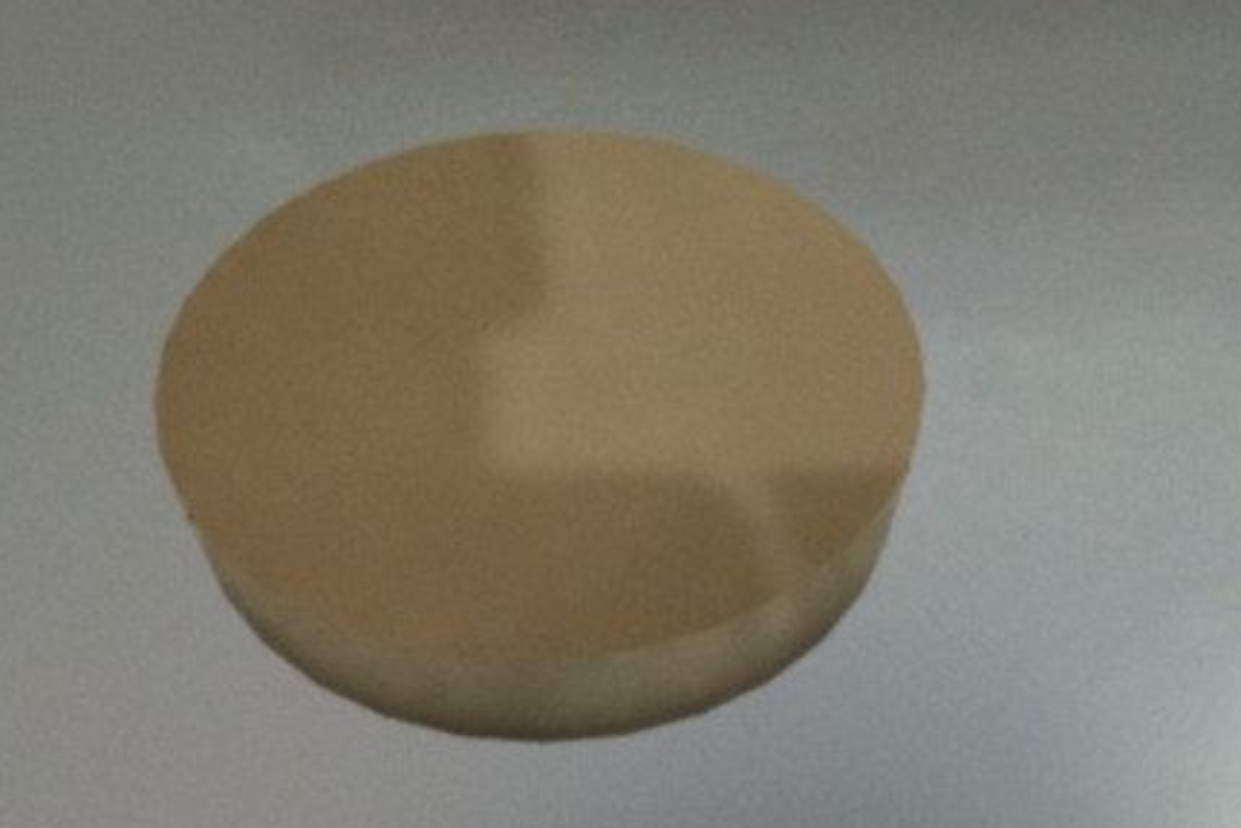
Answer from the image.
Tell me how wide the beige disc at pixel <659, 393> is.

approximately 93 mm

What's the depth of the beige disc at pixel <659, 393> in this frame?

approximately 143 mm

